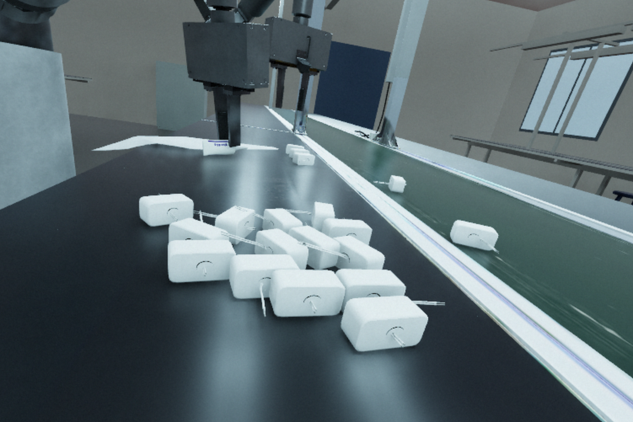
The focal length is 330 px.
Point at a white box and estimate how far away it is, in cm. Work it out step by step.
Location: (324, 287)
Endpoints: (269, 293), (344, 293)
Size in the image = 344 - 269 = 75 px
Actual size ≈ 4.2 cm
Depth = focal length * actual size / size in the image = 330 * 4.2 / 75 = 18.5 cm
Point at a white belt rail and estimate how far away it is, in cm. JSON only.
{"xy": [593, 387], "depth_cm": 16.0}
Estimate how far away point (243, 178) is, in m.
0.46
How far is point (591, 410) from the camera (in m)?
0.15
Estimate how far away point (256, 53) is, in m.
0.48
